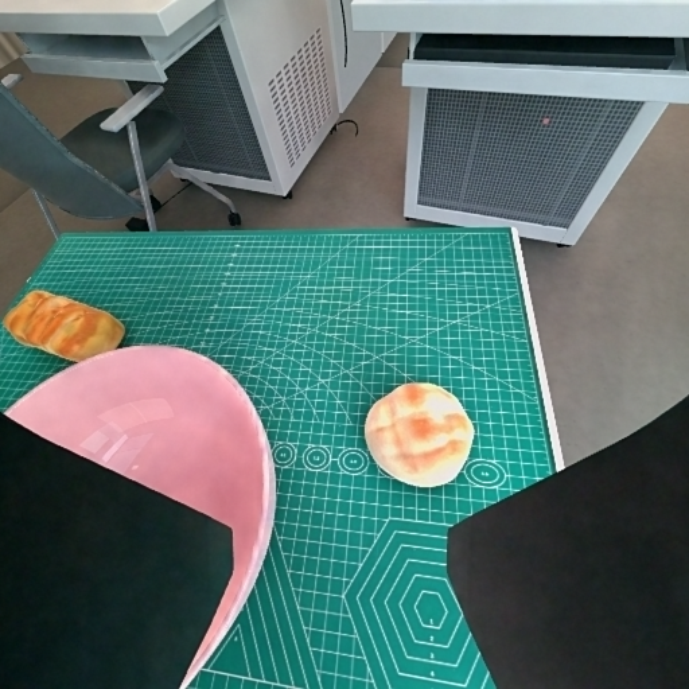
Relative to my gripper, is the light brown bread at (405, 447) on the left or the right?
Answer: Right.
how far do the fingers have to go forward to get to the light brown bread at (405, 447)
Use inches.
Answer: Roughly 5.7 in.
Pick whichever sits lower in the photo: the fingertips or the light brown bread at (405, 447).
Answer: The fingertips.
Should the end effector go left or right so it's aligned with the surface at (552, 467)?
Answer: Right.
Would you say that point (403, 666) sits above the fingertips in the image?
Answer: No.
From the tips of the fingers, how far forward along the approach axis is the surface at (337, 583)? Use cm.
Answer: Roughly 13.8 cm.
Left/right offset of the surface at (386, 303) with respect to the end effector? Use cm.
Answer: 4.5 cm to the right.
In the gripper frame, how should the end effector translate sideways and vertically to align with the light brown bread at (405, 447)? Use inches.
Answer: 1.7 in to the right and 1.4 in down.
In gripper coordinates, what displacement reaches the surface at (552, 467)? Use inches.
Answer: 6.3 in to the right, 2.4 in down and 6.5 in forward.
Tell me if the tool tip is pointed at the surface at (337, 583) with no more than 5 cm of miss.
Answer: No.
